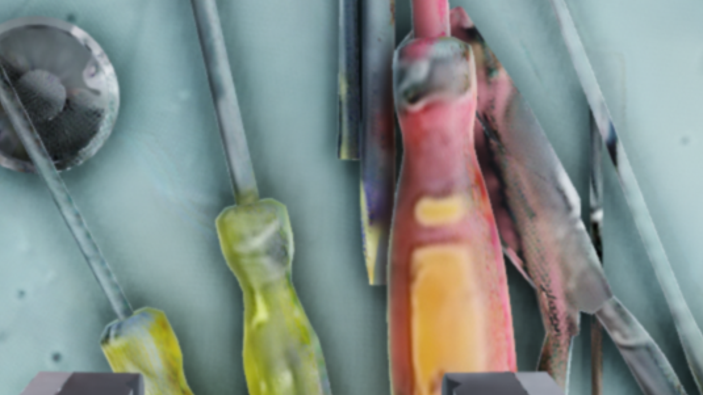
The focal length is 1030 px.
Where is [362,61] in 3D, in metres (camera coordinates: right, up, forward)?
(0.003, 0.034, 0.259)

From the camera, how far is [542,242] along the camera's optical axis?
0.840 feet

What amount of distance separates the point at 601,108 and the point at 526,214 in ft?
0.108

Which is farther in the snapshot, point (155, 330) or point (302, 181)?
point (302, 181)

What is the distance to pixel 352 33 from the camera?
252mm

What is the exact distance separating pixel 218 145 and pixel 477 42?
0.225 ft

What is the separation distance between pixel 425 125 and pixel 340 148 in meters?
0.026

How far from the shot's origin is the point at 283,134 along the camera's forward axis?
0.840 ft

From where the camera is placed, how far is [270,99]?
0.255m

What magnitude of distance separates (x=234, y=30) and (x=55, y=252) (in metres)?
0.070

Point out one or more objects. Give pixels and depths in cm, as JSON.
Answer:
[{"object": "thin dark strip", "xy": [595, 221], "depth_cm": 26.5}, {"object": "yellow screwdriver", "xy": [289, 391], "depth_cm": 23.8}]

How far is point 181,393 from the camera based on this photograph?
0.782 feet

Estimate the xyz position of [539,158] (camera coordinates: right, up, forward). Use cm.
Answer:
(4.6, 1.0, 25.6)

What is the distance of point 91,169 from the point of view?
0.249m

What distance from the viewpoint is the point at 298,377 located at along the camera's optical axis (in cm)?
23.8

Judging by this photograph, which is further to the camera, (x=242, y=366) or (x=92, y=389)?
(x=242, y=366)

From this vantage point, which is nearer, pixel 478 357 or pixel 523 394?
pixel 523 394

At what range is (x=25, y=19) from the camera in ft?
0.772
